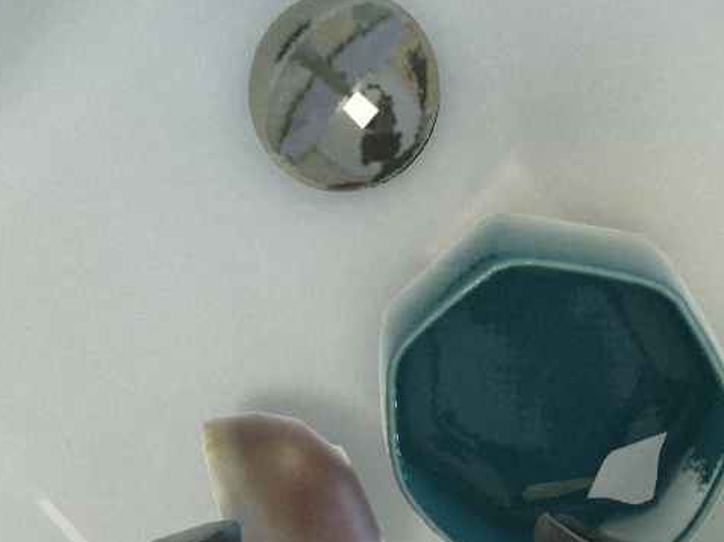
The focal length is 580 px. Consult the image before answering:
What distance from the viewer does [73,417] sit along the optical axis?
240 millimetres

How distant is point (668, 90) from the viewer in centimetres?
18.3

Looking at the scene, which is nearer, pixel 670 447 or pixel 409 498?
pixel 409 498

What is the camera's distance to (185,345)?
0.752ft

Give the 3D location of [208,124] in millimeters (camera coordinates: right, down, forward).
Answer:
(-57, -54, 220)

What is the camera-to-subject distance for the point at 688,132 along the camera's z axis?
0.598 ft

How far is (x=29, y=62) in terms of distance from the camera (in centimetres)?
21.4

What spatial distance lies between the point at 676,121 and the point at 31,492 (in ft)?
0.917

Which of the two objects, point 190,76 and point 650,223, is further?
point 190,76

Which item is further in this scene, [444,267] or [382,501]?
[382,501]

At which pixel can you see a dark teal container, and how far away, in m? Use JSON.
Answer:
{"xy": [592, 312], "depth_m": 0.190}

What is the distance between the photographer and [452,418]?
20.4cm

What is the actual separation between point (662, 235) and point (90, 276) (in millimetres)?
211

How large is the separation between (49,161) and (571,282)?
19.9cm

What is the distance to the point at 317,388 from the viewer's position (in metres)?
0.220

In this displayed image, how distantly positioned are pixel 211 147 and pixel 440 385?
0.122 meters

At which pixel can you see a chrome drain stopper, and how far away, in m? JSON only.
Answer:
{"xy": [365, 53], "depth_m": 0.190}

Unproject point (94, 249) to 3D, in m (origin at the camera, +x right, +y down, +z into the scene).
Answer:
(-0.104, -0.008, 0.233)

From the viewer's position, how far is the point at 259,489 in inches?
6.10
